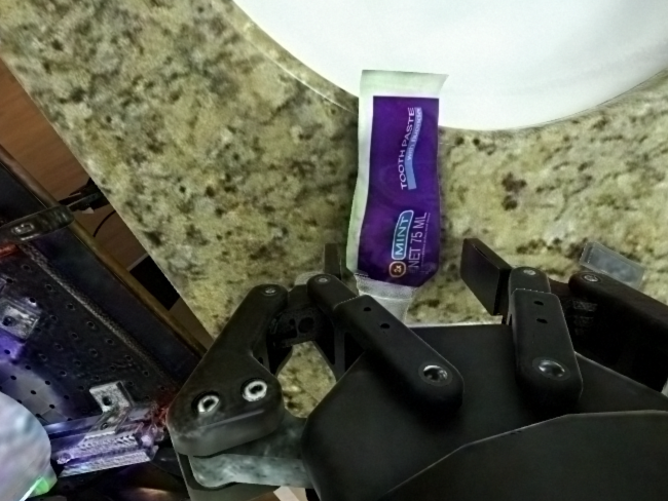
Where along the depth axis is pixel (195, 160), counting from the camera? Report lengths in inches. -> 6.9in
Where along the depth axis is pixel (625, 48), counting from the camera? Report lengths in inches. -> 8.3in
Where along the depth axis is pixel (191, 319), counting from the camera? Report lengths in inches. -> 48.9in
Where along the depth axis is pixel (657, 403), counting from the camera? Report lengths in inches. -> 2.8in
Where along the depth axis is pixel (341, 129), counting from the camera? Report lengths in inches. -> 6.6in
Where along the depth axis is pixel (97, 313), counting from the camera? Report lengths in inches. -> 13.5in
Compute the norm of the vector from pixel (657, 403) to pixel (341, 129). Report lengths in inches. -> 5.9in
